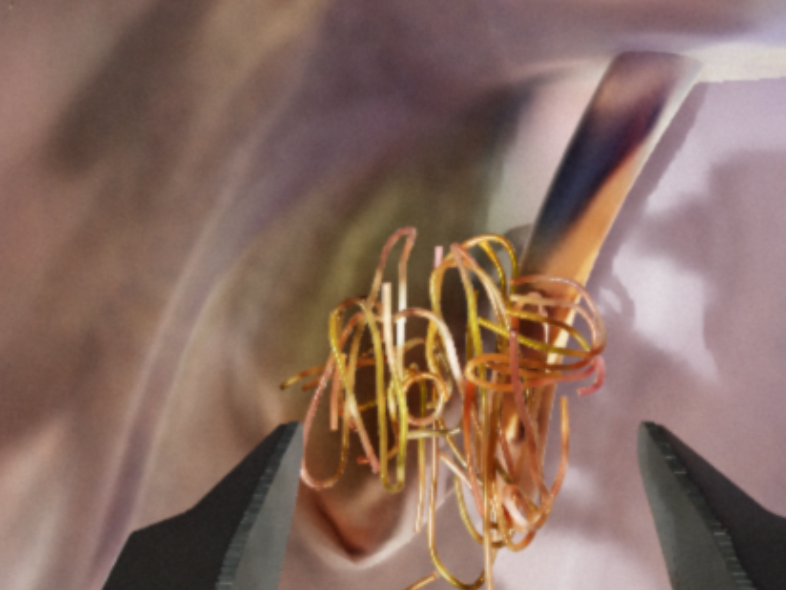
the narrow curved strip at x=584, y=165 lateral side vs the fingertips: Right.
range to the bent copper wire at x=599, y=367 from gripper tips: 8.2 centimeters.
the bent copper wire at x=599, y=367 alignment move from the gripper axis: Right: 3.5 centimeters, down: 2.7 centimeters.
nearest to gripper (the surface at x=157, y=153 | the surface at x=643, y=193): The surface at x=157, y=153.
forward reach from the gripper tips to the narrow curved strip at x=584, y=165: 7.2 centimeters.
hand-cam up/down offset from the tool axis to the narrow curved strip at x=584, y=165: Up: 2.4 centimeters.
